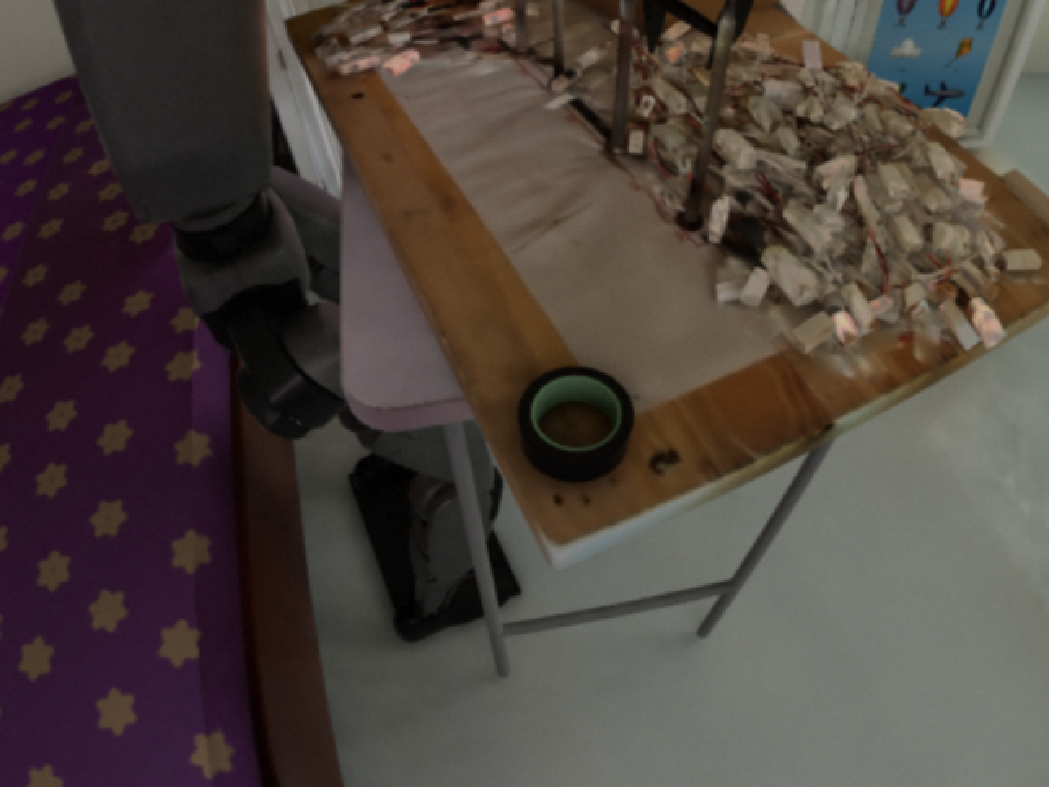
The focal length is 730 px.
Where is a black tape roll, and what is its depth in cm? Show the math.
Pixel: (621, 408)
Endpoints: (518, 424), (633, 424)
Size in the image = 633 - 518 = 115 px
Actual size ≈ 5.2 cm
Distance = focal length * actual size / size in the image = 730 * 5.2 / 115 = 33.0 cm
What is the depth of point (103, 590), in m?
0.69
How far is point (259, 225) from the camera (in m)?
0.60
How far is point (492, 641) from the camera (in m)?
0.91
